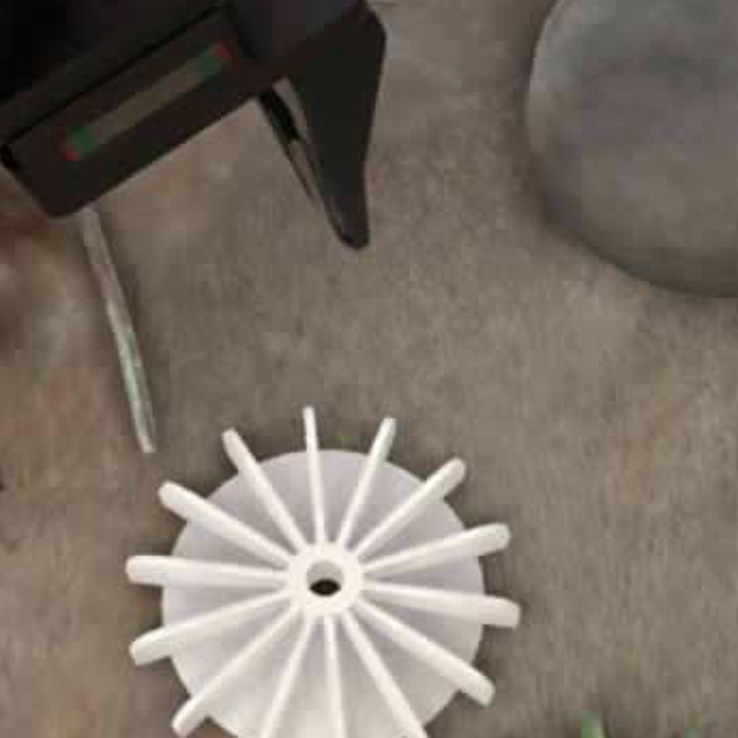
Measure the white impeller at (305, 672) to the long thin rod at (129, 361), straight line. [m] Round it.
0.10

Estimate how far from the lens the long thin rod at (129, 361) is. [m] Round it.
0.43

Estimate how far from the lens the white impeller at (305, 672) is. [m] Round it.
0.39

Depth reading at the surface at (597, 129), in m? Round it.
0.43

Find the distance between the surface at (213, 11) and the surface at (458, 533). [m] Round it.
0.19

